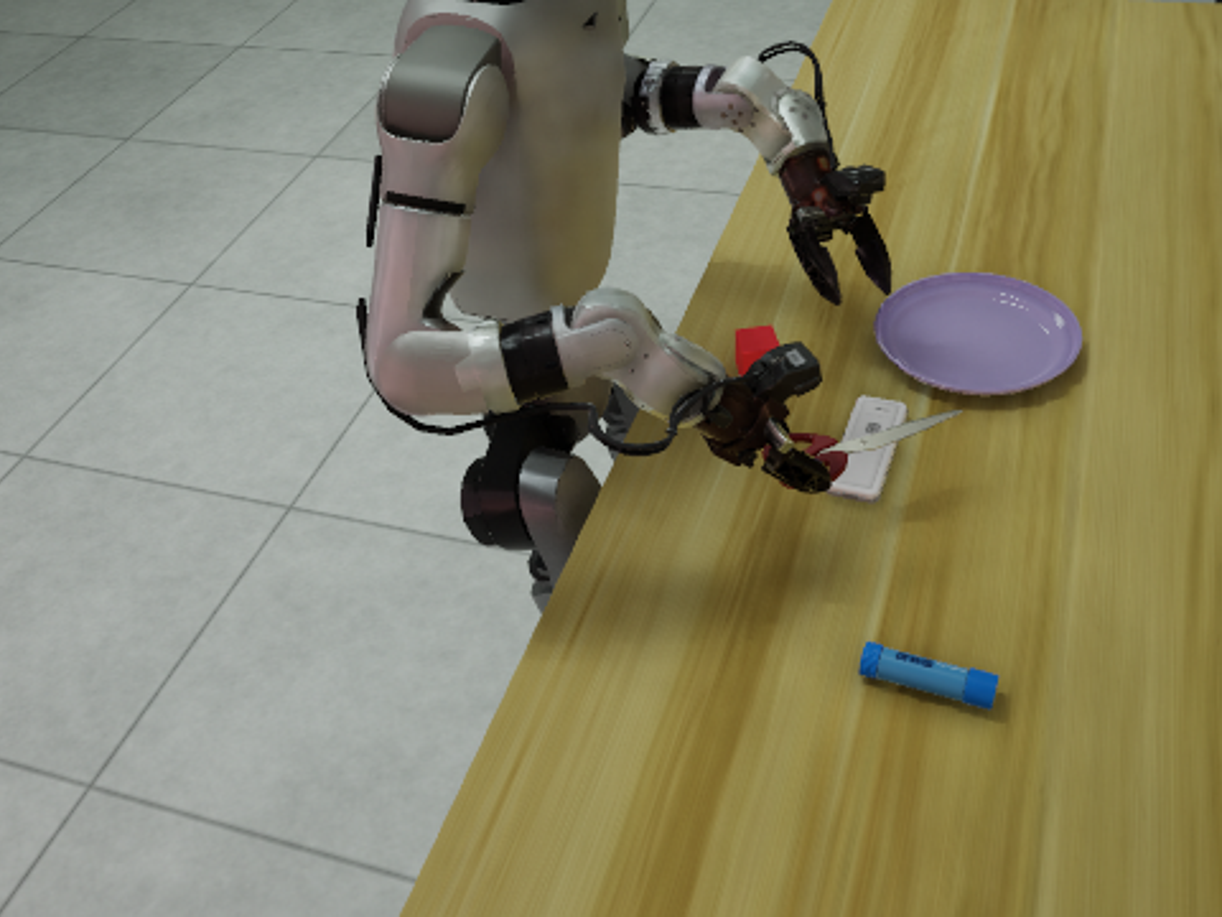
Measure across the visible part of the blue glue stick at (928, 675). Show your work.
True size ~ 9.8 cm
Opposite edges: (860, 658), (994, 692)
Apparent size = sqrt((994 - 860)**2 + (692 - 658)**2) = 138 px
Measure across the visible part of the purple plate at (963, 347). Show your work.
True size ~ 19.7 cm
Opposite edges: (873, 333), (1081, 333)
Apparent size = 1081 - 873 = 208 px
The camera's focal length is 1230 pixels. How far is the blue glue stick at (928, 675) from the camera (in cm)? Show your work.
Distance = focal length * true size / apparent size = 1230 * 9.8 / 138 = 87.3 cm
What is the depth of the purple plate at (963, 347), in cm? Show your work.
Distance = focal length * true size / apparent size = 1230 * 19.7 / 208 = 116.5 cm
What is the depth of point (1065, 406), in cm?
114.2
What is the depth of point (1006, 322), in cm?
123.8
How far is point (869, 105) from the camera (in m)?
1.612
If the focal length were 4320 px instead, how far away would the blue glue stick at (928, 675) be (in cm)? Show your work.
Distance = focal length * true size / apparent size = 4320 * 9.8 / 138 = 306.8 cm
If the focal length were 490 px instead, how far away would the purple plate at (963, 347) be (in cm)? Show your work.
Distance = focal length * true size / apparent size = 490 * 19.7 / 208 = 46.4 cm
